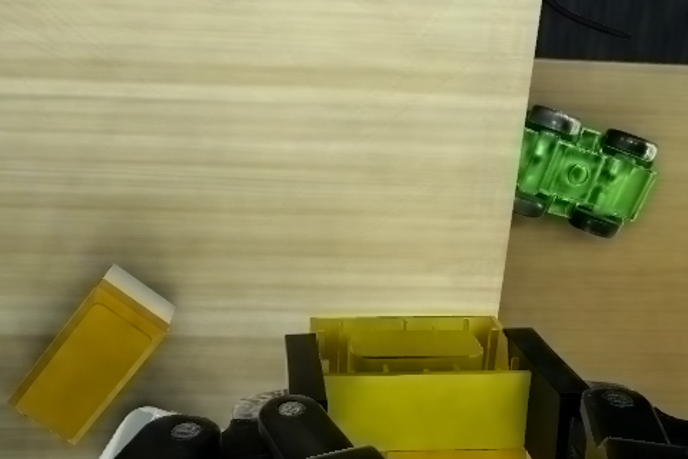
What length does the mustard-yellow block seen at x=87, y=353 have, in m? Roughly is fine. 0.07
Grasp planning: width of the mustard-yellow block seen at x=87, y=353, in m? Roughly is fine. 0.03
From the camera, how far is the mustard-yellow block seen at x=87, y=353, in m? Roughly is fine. 0.26
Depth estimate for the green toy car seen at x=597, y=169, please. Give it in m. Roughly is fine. 0.40
